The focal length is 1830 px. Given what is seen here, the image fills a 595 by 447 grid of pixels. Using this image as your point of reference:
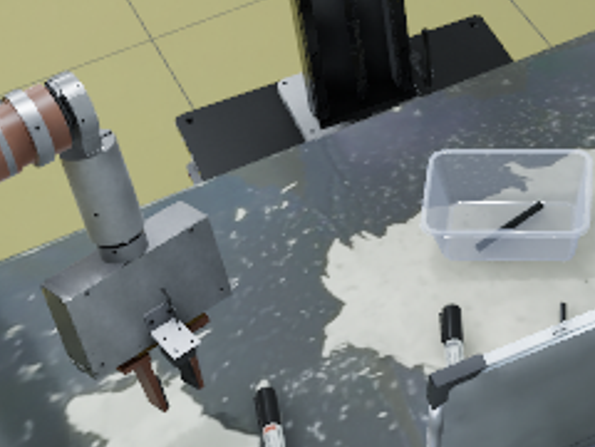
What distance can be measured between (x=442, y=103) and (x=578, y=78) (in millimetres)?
150

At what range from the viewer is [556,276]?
5.791 feet

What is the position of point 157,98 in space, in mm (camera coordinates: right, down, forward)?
(-242, -217, 3199)

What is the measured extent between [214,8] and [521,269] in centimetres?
167.6

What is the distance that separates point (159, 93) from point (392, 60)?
849mm

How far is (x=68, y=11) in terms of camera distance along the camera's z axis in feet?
11.179

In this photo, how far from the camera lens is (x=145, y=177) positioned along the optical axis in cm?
306.1

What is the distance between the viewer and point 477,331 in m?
1.731

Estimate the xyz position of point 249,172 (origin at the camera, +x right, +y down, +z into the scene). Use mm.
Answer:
(-50, -53, 1930)

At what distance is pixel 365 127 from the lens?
6.409 ft

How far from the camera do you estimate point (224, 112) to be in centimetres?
256.0

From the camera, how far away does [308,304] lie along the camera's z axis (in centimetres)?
178.6

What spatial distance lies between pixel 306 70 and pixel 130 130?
80.7cm

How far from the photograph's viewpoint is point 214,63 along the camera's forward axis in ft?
10.645
